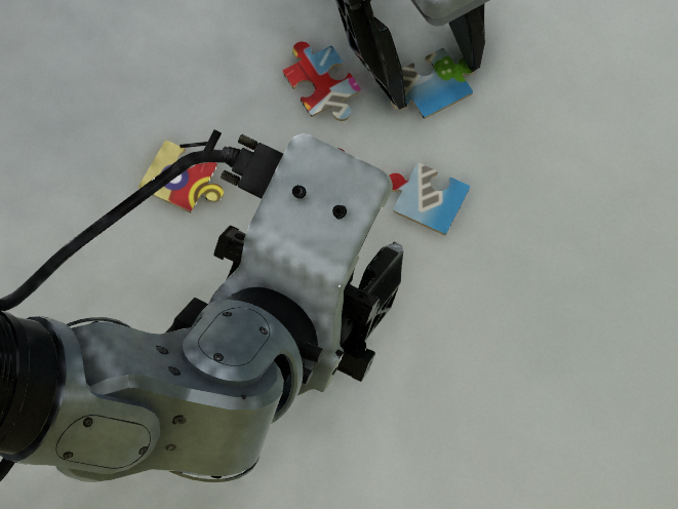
Operator: What depth would a depth sensor at the camera report for pixel 387,283?
Robot: 1.2 metres
Operator: How far into the scene is pixel 613,140, counting from the camera?
Robot: 1.3 metres
Operator: Tell me if pixel 478,20 is nearer to the camera than 0.5 metres. Return a boolean.
Robot: False
Operator: Depth estimate for pixel 86,52, please.
Robot: 1.3 metres
Operator: Can you tell if pixel 273,88 is more than 0.7 metres away from the camera? Return a boolean.
Robot: True
Operator: Find the distance between pixel 64,17 and the camera.
Robot: 1.3 metres
Operator: Say the depth of pixel 669,327.
Robot: 1.2 metres
